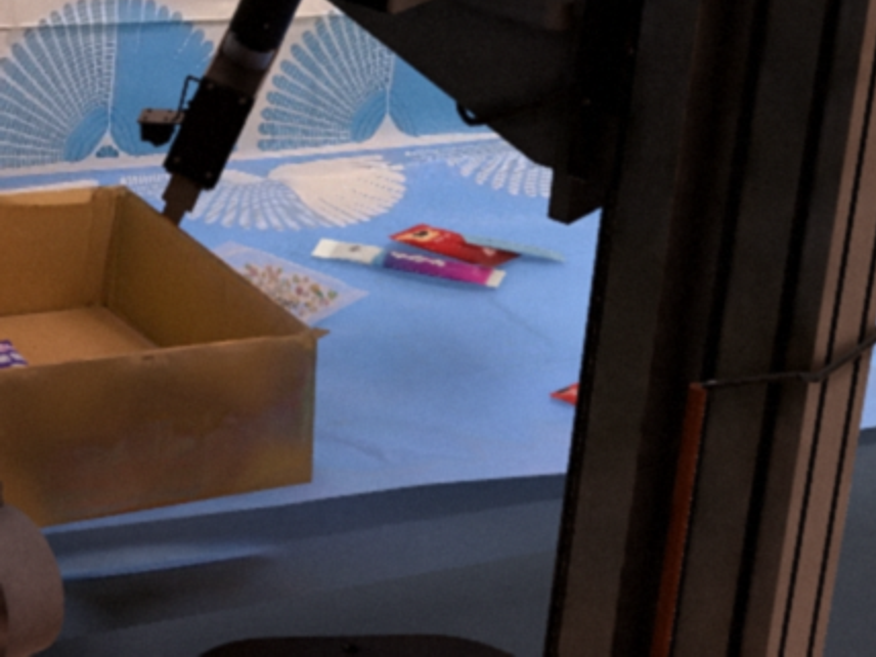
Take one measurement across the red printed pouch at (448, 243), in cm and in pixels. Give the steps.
Physical size ≈ 9.6 cm
Edges: (405, 231), (507, 261)
Size in pixels = √((507 − 405)² + (261 − 231)²) = 106 px
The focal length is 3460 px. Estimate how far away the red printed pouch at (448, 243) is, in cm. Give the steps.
Depth = focal length × physical size ÷ size in pixels = 3460 × 9.6 ÷ 106 = 313.4 cm
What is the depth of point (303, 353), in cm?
245.9
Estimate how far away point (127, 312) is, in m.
2.697
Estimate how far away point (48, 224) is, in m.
2.660
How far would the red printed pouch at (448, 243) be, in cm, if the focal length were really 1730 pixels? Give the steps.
Depth = focal length × physical size ÷ size in pixels = 1730 × 9.6 ÷ 106 = 156.7 cm
